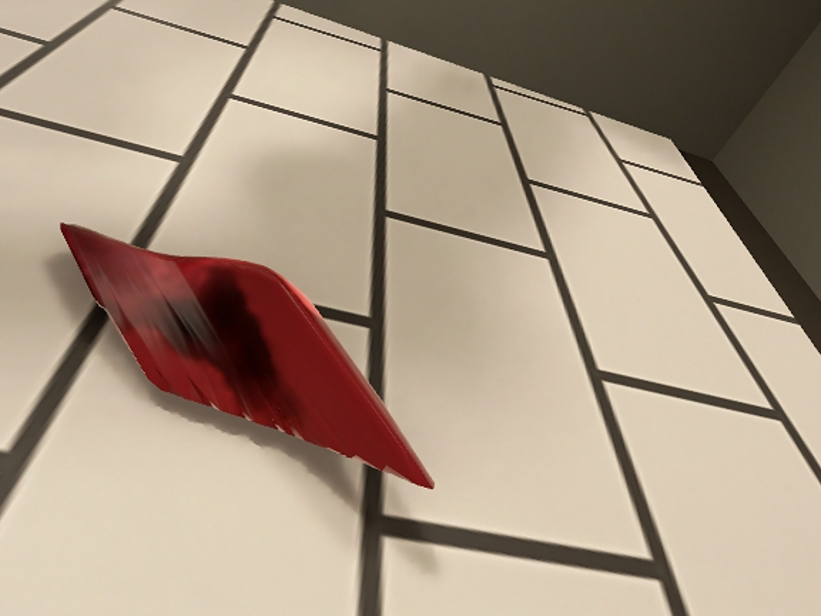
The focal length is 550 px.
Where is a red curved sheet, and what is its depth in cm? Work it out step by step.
Pixel: (265, 345)
Endpoints: (226, 411), (277, 272)
Apparent size = sqrt((277 - 226)^2 + (411 - 272)^2) = 148 px
True size: about 3.1 cm
Distance from the camera = focal length * true size / apparent size = 550 * 3.1 / 148 = 11.5 cm
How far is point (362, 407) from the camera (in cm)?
10.1
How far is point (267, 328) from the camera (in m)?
0.114
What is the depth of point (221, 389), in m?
0.114
